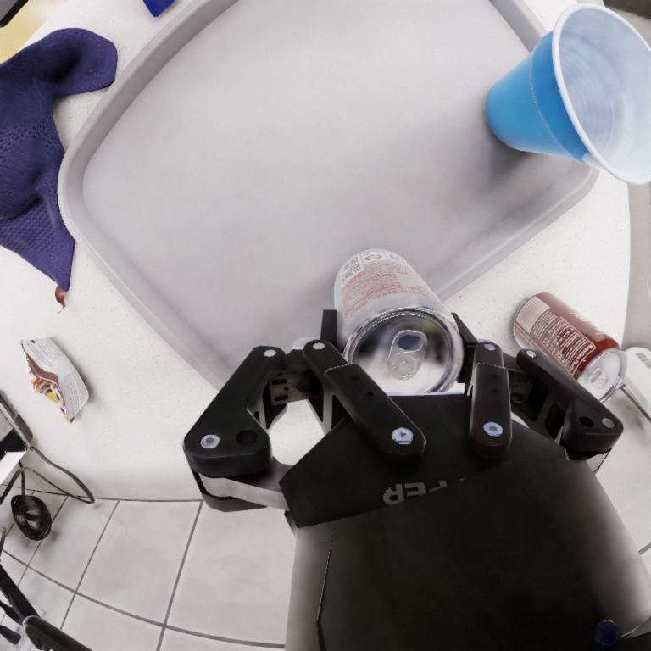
Input: Which object lies further away from the lens, the power cord at pixel <59, 468> or the blue plastic cup at pixel <547, 102>?
Output: The power cord
Input: What's the z-distance of the surface at <66, 309> from the camera?
Output: 26.7cm
Input: What distance separates the blue plastic cup at pixel <547, 102> from the power cord at pixel <59, 468>?
Output: 73.8cm
Input: Which is the more faraway one, the surface at <579, 392> or the surface at <101, 186>?
Output: The surface at <101, 186>
Input: Where along the depth axis is the surface at <286, 441>, counting from the camera?
Output: 33.0cm
Input: Which of the surface at <390, 537> or the surface at <118, 207> is the shorter distance from the camera?
Output: The surface at <390, 537>
